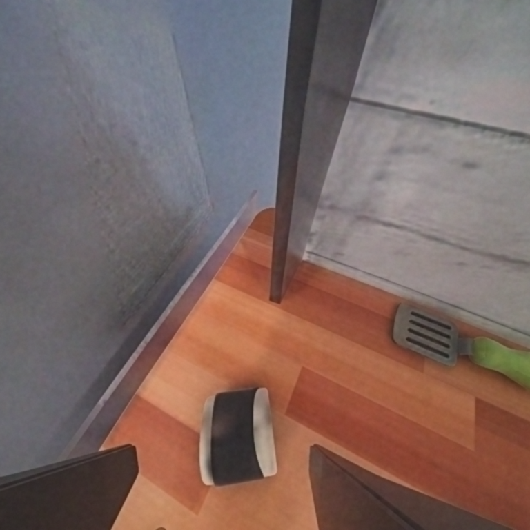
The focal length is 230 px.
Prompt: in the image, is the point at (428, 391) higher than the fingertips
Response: Yes.

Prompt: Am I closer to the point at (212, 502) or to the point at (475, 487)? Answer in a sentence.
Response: The point at (212, 502) — that one's closer.

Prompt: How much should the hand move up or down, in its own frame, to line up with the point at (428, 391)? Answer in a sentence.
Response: The gripper should go 29 mm down.

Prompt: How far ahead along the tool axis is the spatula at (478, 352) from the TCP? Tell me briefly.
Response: 67 mm ahead.

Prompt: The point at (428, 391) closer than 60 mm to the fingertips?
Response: no

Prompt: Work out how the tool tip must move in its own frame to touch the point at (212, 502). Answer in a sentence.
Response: Shift 13 mm left, 66 mm down and 29 mm forward.

